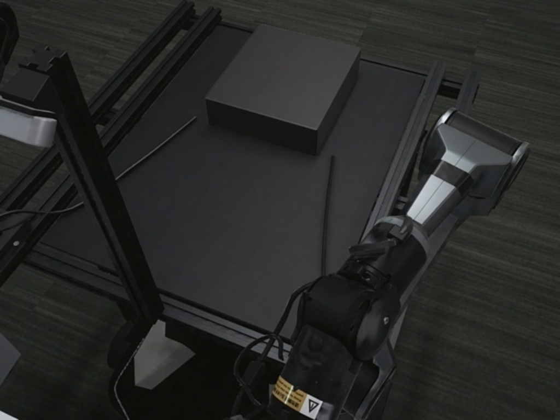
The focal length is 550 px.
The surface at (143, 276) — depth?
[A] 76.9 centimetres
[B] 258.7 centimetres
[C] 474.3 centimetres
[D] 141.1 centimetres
A
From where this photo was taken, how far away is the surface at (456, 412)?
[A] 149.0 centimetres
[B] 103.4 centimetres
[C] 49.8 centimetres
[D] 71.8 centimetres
A
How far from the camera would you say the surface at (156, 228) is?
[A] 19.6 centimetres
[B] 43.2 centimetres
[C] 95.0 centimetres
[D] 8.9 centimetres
C
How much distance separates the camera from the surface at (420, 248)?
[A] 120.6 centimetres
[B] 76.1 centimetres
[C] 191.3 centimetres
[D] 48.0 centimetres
D
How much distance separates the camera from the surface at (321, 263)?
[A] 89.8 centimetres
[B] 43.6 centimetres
A
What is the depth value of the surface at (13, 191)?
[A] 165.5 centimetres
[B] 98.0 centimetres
B
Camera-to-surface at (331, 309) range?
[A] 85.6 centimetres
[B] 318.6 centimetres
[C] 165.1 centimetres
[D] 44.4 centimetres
D
